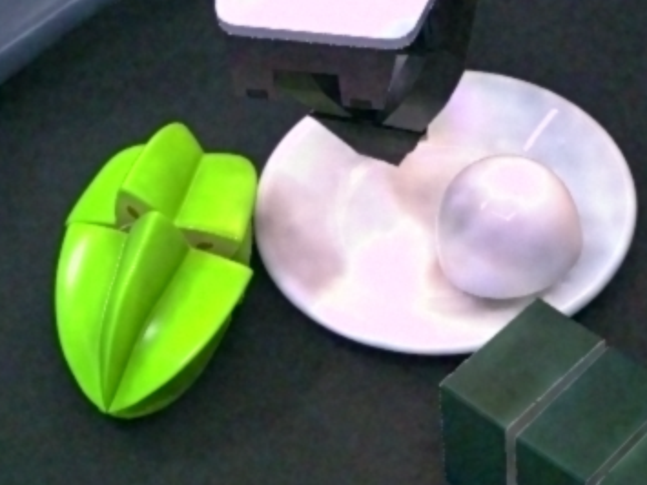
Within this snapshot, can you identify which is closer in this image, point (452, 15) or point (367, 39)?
point (367, 39)

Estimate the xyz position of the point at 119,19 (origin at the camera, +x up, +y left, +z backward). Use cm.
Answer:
(6.4, 5.8, -81.3)

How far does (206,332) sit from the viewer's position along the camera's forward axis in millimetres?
696

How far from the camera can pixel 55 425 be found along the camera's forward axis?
71.6 cm

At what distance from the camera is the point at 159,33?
808 millimetres

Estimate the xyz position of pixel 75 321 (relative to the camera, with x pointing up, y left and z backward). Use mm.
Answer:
(-20, 61, -703)

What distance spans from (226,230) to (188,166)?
23 mm

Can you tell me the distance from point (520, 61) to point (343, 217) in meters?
0.077

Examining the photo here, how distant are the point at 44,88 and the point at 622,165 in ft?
0.546

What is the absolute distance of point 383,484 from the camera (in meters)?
0.697

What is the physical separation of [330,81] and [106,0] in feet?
0.404

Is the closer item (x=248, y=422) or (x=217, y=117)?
(x=248, y=422)

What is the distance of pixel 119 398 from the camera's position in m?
0.696

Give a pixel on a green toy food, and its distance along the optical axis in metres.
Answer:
(130, 358), 0.697 metres

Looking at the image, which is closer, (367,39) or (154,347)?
(367,39)

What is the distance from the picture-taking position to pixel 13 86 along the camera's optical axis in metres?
0.798

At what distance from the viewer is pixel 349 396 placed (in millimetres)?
716

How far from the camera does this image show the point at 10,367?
73.0 cm
